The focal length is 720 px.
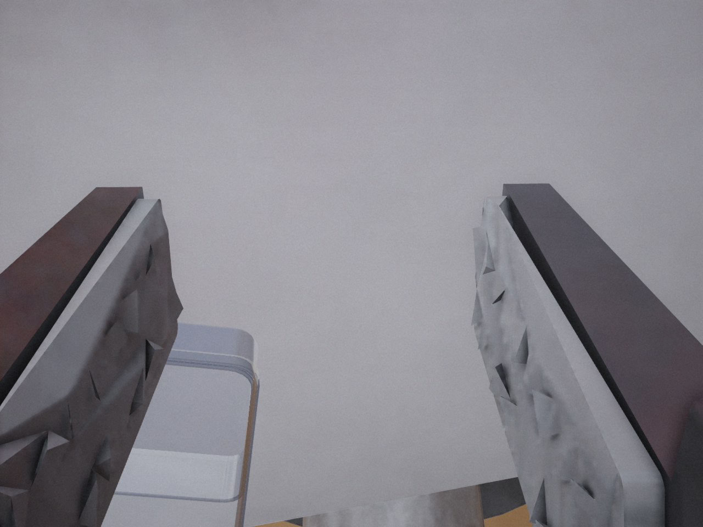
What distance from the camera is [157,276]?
65 millimetres

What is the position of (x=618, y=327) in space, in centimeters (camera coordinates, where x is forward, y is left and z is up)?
(4.5, -1.7, -0.4)

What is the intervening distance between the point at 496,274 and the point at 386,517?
0.58 m

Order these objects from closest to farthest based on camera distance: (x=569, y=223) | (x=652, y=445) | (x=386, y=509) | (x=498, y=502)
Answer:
(x=652, y=445) → (x=569, y=223) → (x=386, y=509) → (x=498, y=502)

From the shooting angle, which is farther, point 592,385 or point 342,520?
point 342,520

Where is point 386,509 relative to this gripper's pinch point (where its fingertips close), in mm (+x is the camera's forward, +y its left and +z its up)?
(532, -32, -206)

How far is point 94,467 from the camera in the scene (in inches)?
1.94

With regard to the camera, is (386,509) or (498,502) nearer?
(386,509)

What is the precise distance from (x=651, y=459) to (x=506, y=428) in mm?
21

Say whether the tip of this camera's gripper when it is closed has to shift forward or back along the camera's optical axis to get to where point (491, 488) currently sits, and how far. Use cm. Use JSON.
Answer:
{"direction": "forward", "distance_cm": 84.1}

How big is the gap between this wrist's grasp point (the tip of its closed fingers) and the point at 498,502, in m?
0.93

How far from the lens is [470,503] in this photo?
25.31 inches

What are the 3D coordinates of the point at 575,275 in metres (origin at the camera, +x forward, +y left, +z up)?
(0.052, -0.016, -0.001)

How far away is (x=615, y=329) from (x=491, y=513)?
3.202 feet

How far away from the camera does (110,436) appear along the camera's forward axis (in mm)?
52

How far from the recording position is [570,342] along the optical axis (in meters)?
0.04

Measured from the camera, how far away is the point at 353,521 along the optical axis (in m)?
0.60

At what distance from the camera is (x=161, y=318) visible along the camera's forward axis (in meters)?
0.07

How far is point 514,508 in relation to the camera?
3.088 feet

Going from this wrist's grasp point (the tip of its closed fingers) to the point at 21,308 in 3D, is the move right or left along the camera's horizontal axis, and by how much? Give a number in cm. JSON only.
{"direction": "left", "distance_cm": 1.9}

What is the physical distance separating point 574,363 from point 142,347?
0.118 ft

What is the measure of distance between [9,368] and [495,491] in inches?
37.04

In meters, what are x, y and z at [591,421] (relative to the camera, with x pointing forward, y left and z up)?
(0.038, -0.013, -0.008)

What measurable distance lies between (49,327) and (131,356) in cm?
1.2

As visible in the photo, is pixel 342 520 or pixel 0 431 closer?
pixel 0 431

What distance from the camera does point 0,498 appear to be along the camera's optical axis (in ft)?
0.12

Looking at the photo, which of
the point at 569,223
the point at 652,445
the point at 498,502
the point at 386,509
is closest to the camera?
the point at 652,445
